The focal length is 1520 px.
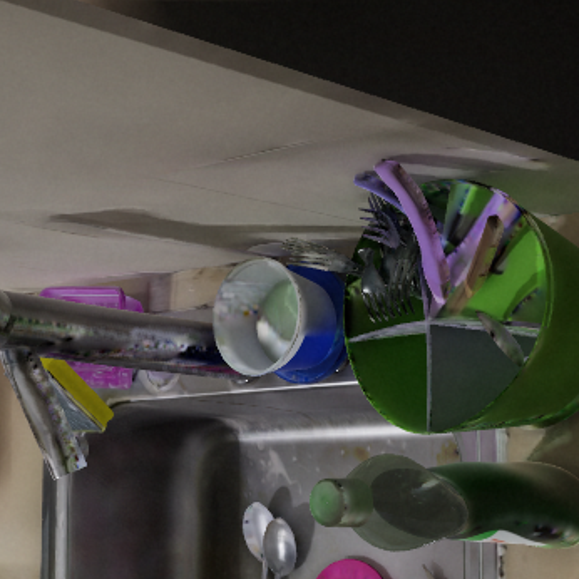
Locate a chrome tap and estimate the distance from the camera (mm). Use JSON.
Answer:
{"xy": [141, 335], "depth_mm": 1235}

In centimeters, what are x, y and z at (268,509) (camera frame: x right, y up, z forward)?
(-2.1, -22.2, 152.5)

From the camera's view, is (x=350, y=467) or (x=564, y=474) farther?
(x=350, y=467)

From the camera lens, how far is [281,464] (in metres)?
1.518

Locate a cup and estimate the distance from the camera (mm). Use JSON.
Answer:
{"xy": [263, 325], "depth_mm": 1311}

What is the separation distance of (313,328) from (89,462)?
370 mm

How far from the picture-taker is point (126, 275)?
1.445 meters

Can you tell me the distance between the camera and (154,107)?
0.846 m

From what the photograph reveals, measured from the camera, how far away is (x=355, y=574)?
1.436 meters

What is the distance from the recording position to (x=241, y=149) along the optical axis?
0.943m

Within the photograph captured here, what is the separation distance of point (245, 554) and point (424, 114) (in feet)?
2.563

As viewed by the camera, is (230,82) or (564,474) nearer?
(230,82)

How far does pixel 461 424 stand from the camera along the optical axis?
1.016 metres

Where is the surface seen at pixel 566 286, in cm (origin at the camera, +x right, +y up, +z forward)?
(18.1, 0.2, 99.6)

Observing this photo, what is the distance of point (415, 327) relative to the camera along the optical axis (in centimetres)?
105.9

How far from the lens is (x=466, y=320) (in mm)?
1014

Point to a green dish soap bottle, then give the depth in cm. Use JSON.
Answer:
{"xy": [402, 506], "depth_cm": 96.7}

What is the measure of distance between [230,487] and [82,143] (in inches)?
27.72

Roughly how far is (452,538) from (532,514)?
0.060 meters
